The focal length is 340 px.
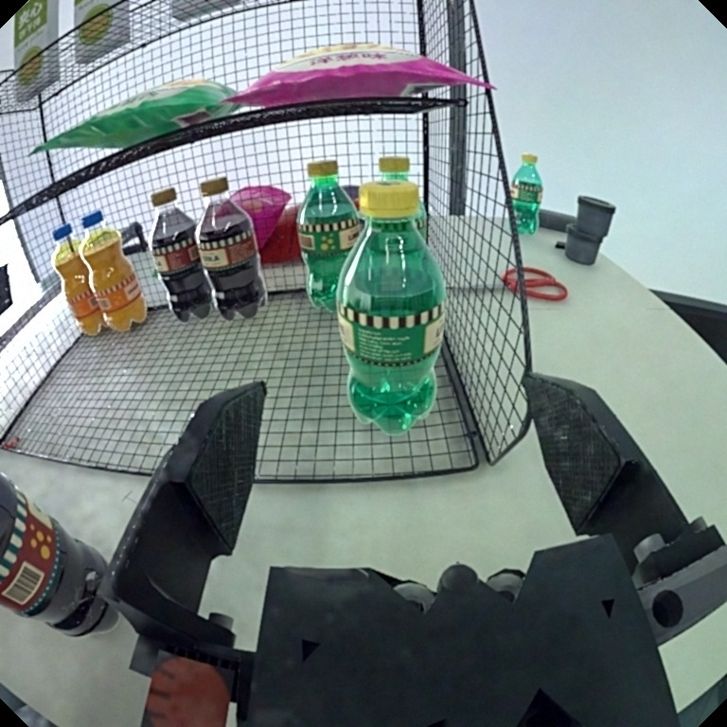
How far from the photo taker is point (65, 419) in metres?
0.25

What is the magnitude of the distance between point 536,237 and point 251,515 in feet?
2.08

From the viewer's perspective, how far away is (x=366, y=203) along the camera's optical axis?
0.478 feet

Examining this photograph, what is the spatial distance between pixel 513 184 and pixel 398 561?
607 mm

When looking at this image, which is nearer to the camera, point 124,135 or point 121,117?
point 121,117

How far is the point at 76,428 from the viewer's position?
24.5 cm

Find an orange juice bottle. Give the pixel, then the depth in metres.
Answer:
[114, 297], 0.334 metres

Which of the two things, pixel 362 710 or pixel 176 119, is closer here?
pixel 362 710

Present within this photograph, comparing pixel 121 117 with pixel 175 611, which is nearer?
pixel 175 611

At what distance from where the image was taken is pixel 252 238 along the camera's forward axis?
317mm

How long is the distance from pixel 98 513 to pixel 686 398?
52.0 cm

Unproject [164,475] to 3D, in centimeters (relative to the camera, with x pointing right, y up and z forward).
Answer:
(-3.9, -2.2, 5.6)

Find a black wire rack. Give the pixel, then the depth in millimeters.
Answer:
(386, 100), 145 millimeters

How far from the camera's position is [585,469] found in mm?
65

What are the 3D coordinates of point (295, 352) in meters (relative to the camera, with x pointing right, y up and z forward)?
(-0.063, 0.010, 0.315)

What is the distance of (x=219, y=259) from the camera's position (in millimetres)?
303

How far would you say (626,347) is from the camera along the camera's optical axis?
0.29 meters

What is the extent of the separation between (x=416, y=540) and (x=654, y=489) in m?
0.15

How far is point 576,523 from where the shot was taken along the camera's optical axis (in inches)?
2.60

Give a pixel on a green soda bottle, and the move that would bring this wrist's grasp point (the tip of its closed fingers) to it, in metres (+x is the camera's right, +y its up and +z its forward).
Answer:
[393, 357], offset (0.007, 0.009, 0.071)

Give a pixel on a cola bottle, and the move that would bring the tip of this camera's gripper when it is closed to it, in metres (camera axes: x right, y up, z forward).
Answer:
(234, 239), offset (-0.133, 0.125, 0.191)
